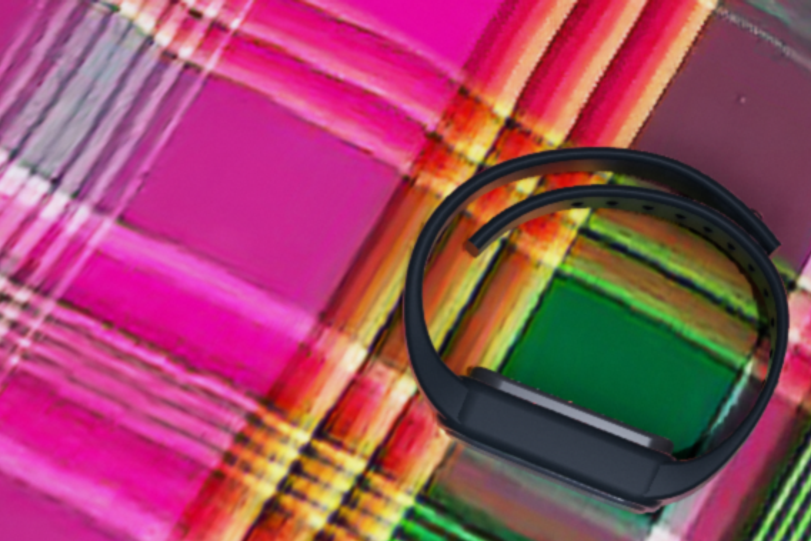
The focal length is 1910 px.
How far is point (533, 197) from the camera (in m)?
0.319
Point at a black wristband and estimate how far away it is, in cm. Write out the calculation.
Position in the image: (463, 403)
Endpoints: (417, 241), (776, 386)
Apparent span = sqrt((776 - 417)^2 + (386 - 241)^2) = 387 px
Actual span ≈ 6.4 cm
Distance = focal length * actual span / apparent span = 1910 * 6.4 / 387 = 31.6 cm
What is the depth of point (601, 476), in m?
0.313
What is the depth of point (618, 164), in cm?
32.5
